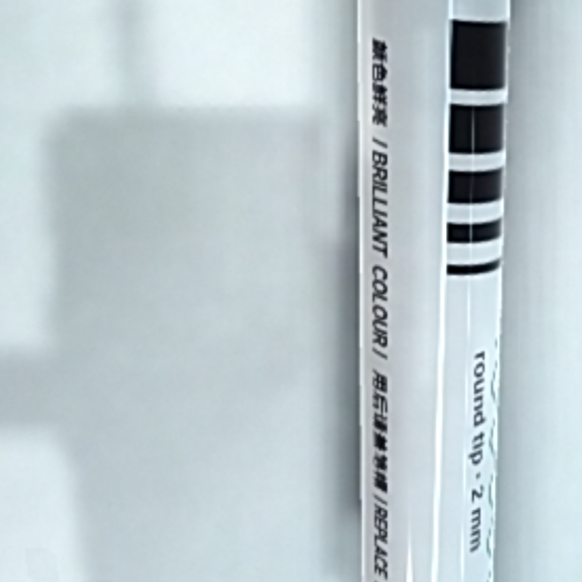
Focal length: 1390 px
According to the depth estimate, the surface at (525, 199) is 14.9 centimeters from the camera.
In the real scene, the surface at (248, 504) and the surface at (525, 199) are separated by 5.0 centimeters, point to point.
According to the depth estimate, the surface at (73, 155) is 15.2 centimeters from the camera.
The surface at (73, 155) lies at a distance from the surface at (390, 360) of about 4.1 centimeters.
